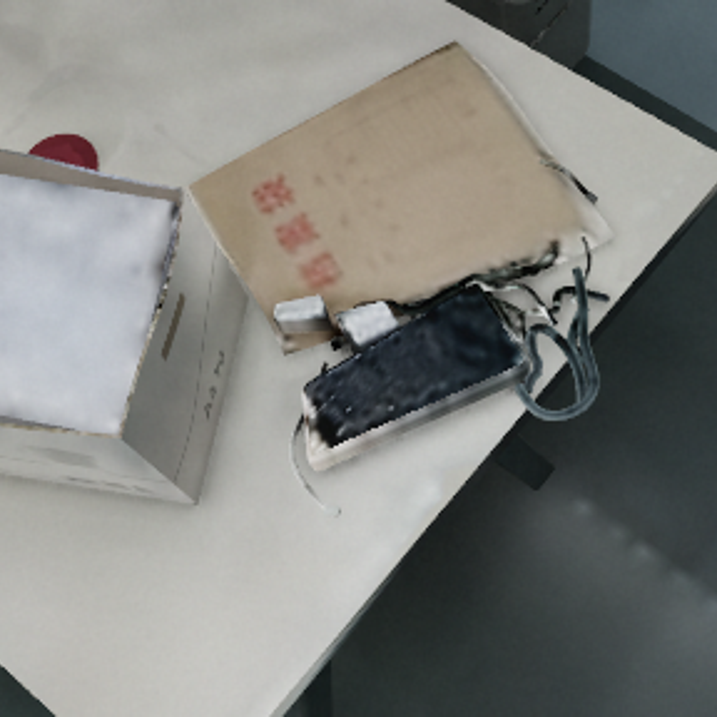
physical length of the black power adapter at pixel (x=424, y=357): 0.22 m.
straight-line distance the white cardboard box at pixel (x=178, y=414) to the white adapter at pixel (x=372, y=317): 0.23 m.
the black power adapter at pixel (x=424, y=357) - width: 0.09 m.
